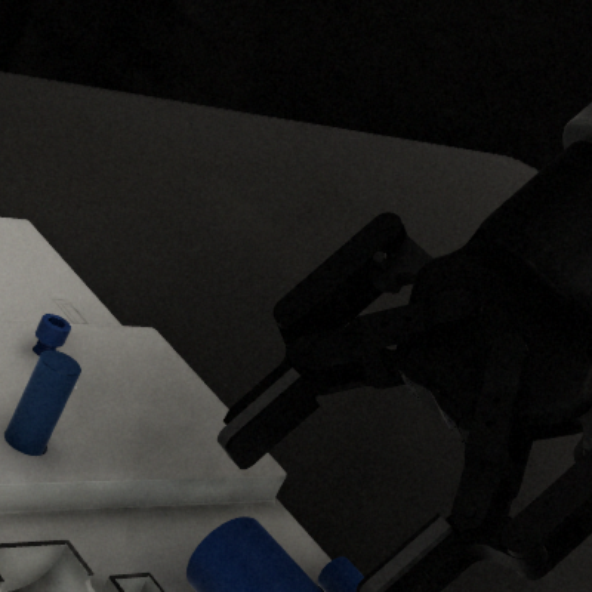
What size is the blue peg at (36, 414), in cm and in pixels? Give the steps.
Real size ≈ 3.9 cm
Opposite edges: (20, 451), (65, 353)
Size in the image = √((65 − 20)² + (451 − 353)²) = 108 px
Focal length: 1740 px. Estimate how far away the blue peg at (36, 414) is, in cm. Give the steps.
Depth = focal length × real size / size in the image = 1740 × 3.9 / 108 = 62.8 cm
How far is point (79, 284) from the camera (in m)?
0.812
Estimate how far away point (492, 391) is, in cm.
58.4
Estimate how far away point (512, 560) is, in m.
0.566
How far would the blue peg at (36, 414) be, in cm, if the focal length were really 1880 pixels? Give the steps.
Depth = focal length × real size / size in the image = 1880 × 3.9 / 108 = 67.9 cm
